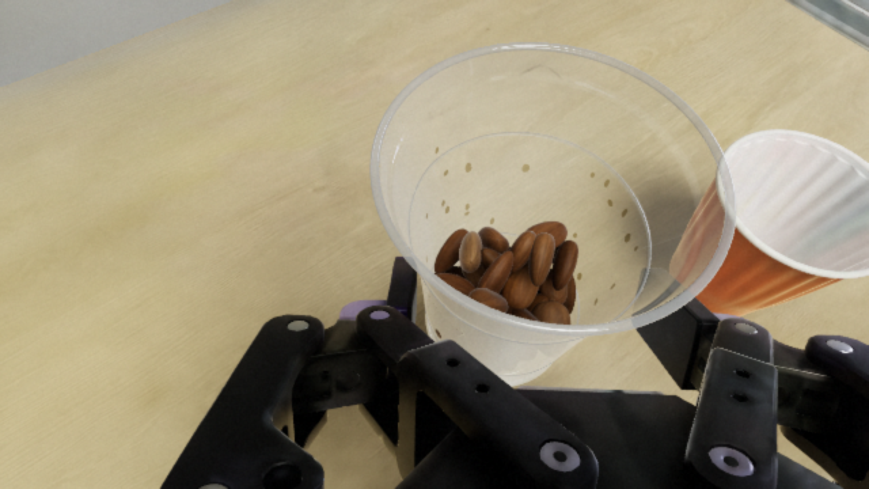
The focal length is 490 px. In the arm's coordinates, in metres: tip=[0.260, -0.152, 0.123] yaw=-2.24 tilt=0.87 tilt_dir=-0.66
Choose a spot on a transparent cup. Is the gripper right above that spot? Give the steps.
Transparent cup: pixel (561, 99)
Where the gripper would land: (510, 308)
Gap right in the image ≈ 0.012 m
Gap up in the image ≈ 0.054 m
Image right, in the arm's axes = (cos(yaw), sin(yaw)) = (cos(-2.24), sin(-2.24)) = (-0.620, -0.784)
Image up, in the arm's axes = (-sin(yaw), cos(yaw)) = (0.784, -0.620)
Move = gap right × image right + gap up × image up = 0.012 × (-0.620, -0.784) + 0.054 × (0.784, -0.620) = (0.035, -0.043) m
Target = tip + move = (0.260, -0.152) + (0.035, -0.043) = (0.295, -0.195) m
Length of the move = √(0.035² + (-0.043)²) = 0.055 m
Lined up (within 0.02 m)? 0.055 ≥ 0.02, so no
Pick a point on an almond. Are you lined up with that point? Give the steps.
Almond: pixel (532, 246)
Where the gripper would land: (510, 308)
Gap right in the image ≈ 0.007 m
Gap up in the image ≈ 0.020 m
Image right, in the arm's axes = (cos(yaw), sin(yaw)) = (cos(-2.24), sin(-2.24)) = (-0.620, -0.784)
Image up, in the arm's axes = (-sin(yaw), cos(yaw)) = (0.784, -0.620)
Move = gap right × image right + gap up × image up = 0.007 × (-0.620, -0.784) + 0.020 × (0.784, -0.620) = (0.011, -0.018) m
Target = tip + move = (0.260, -0.152) + (0.011, -0.018) = (0.271, -0.170) m
Length of the move = √(0.011² + (-0.018)²) = 0.021 m
Lined up (within 0.02 m)? 0.021 ≥ 0.02, so no
